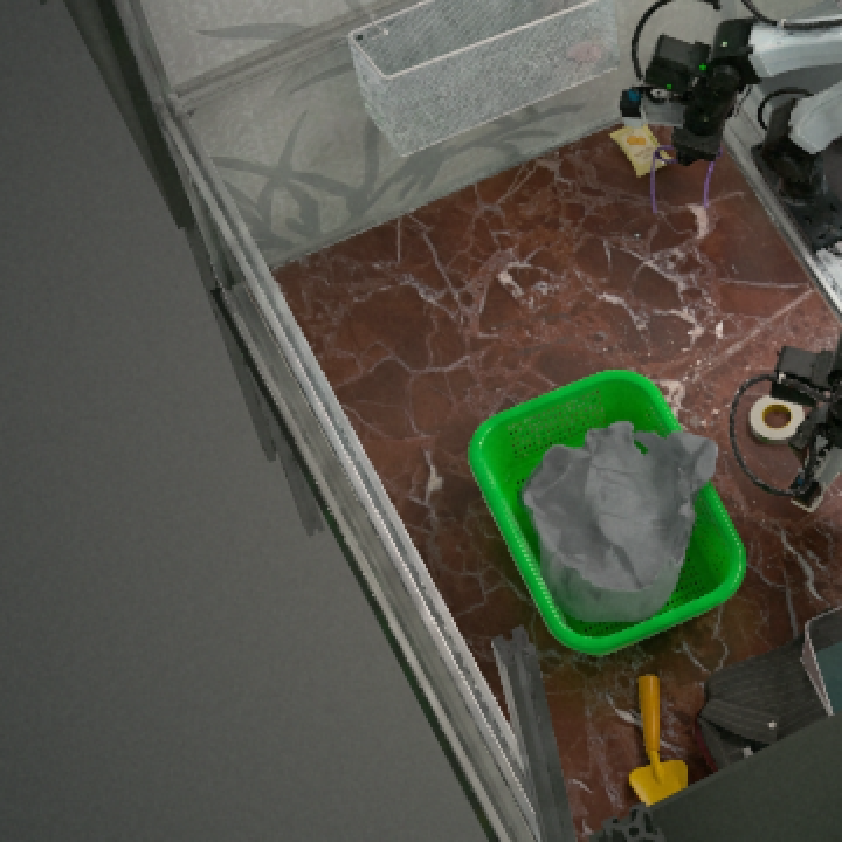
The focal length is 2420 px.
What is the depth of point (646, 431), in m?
3.217
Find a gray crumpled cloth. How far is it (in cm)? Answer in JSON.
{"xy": [606, 501], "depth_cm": 315.3}
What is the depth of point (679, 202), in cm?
346.3
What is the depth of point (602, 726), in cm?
303.5
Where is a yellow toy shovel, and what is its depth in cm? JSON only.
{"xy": [658, 773], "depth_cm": 298.4}
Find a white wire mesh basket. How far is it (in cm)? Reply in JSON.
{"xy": [380, 106], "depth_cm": 323.7}
